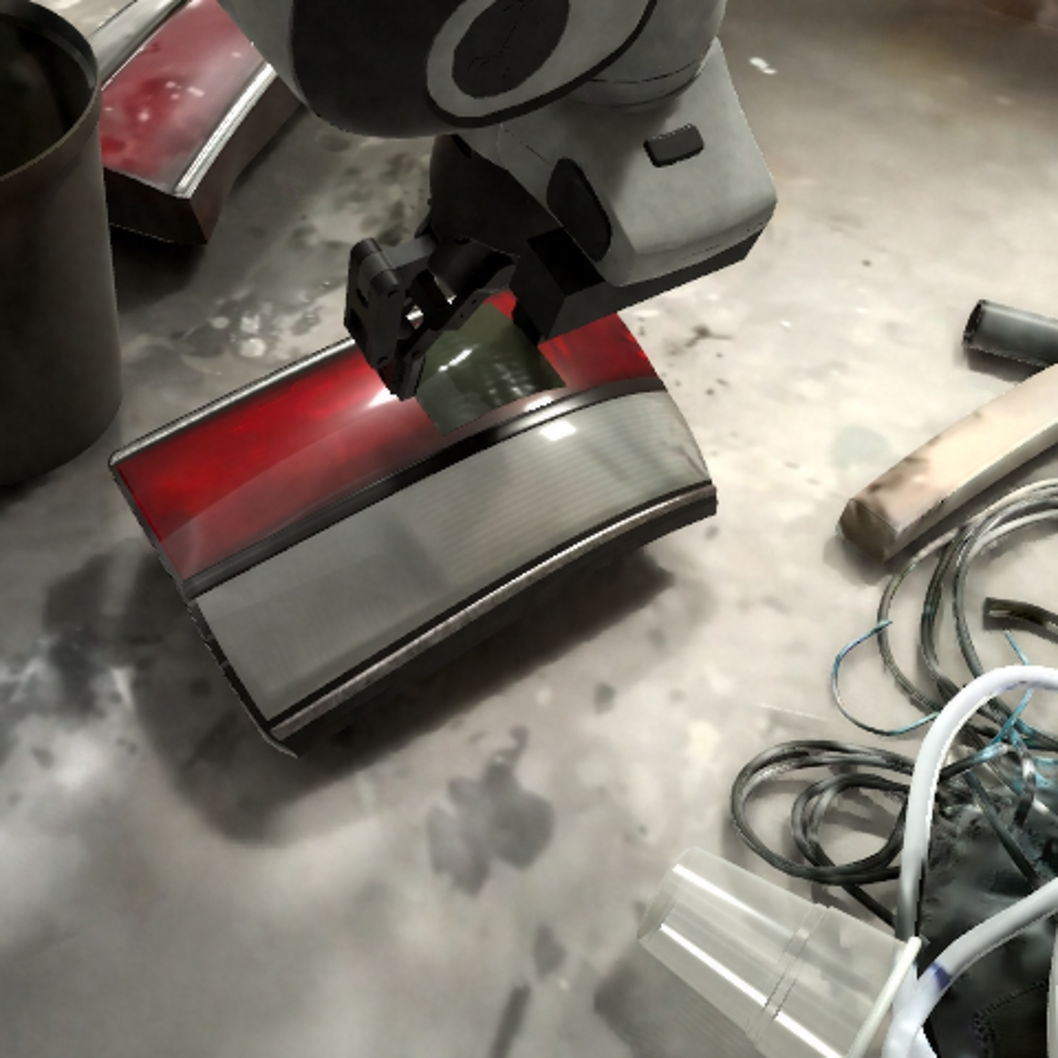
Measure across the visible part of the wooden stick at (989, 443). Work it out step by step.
Actual size ≈ 4.4 cm
Endpoints: (970, 414), (1009, 473)
Size in pixels = √((1009 - 970)² + (473 - 414)²) = 71 px
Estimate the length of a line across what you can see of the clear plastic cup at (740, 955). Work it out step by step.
Actual size ≈ 9.8 cm
Endpoints: (643, 915), (885, 1015)
Size in pixels = √((885 - 643)² + (1015 - 915)²) = 262 px
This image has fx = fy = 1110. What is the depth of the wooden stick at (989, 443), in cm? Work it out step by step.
Depth = focal length × actual size / size in pixels = 1110 × 4.4 / 71 = 68.8 cm
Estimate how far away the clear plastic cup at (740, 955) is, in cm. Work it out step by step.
Depth = focal length × actual size / size in pixels = 1110 × 9.8 / 262 = 41.5 cm
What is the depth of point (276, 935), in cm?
50.1
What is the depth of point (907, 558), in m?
0.644
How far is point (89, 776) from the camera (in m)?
0.546
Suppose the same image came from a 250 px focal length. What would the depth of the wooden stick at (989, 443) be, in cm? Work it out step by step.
Depth = focal length × actual size / size in pixels = 250 × 4.4 / 71 = 15.5 cm
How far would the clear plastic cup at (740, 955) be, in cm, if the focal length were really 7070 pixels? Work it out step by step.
Depth = focal length × actual size / size in pixels = 7070 × 9.8 / 262 = 264.5 cm
